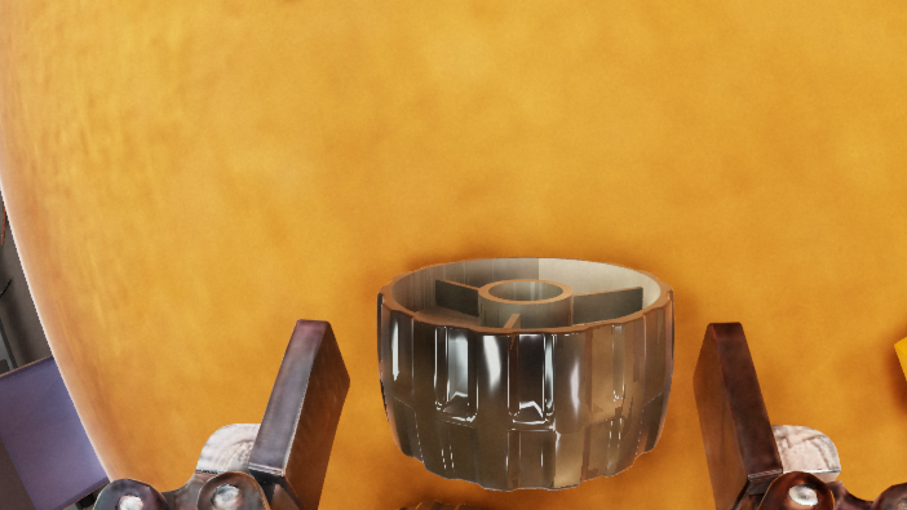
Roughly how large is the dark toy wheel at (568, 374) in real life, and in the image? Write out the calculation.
Actual span: about 5.4 cm
Edges: (378, 374), (672, 374)
Span in pixels = 672 - 378 = 294 px
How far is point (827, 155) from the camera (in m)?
0.139
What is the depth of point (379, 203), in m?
0.158
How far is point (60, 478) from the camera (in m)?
0.237
